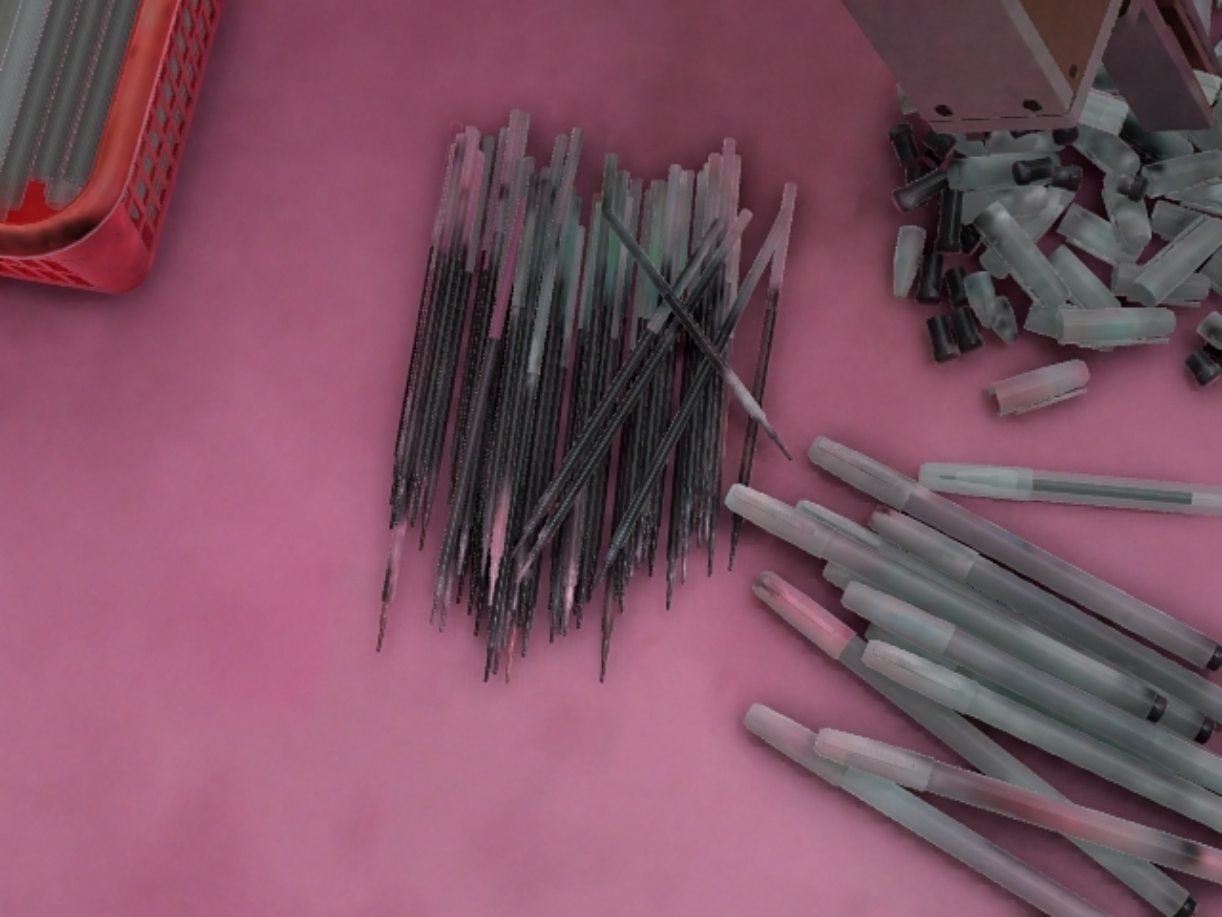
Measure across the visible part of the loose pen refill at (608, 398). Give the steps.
Actual span: about 9.8 cm
Edge pixels: (511, 557), (668, 303)
Apparent span = sqrt((668 - 511)^2 + (557 - 303)^2) = 299 px
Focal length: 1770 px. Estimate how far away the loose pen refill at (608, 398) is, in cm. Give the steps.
Distance from the camera = focal length * actual span / apparent span = 1770 * 9.8 / 299 = 58.0 cm
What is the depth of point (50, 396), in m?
0.603
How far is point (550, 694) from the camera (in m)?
0.565
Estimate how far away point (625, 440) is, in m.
0.579
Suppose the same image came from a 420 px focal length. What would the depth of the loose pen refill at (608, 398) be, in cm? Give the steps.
Distance from the camera = focal length * actual span / apparent span = 420 * 9.8 / 299 = 13.8 cm
